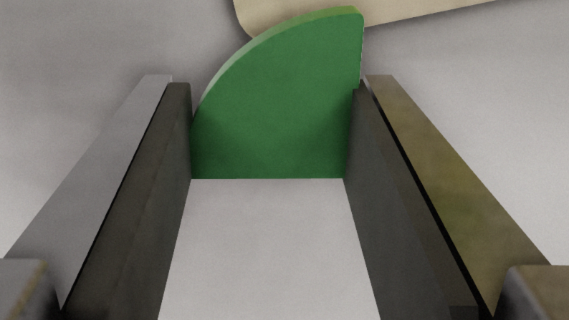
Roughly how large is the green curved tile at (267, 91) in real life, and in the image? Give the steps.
Real span ≈ 2.1 cm
Edge pixels: (204, 91), (352, 91)
Apparent span = 352 − 204 = 148 px
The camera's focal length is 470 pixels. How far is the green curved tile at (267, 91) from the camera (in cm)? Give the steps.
Depth = focal length × real span / apparent span = 470 × 2.1 / 148 = 6.7 cm
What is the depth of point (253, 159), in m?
0.070
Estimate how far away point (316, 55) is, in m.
0.063
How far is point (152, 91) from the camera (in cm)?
6.5
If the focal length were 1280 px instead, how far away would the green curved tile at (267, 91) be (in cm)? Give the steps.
Depth = focal length × real span / apparent span = 1280 × 2.1 / 148 = 18.2 cm
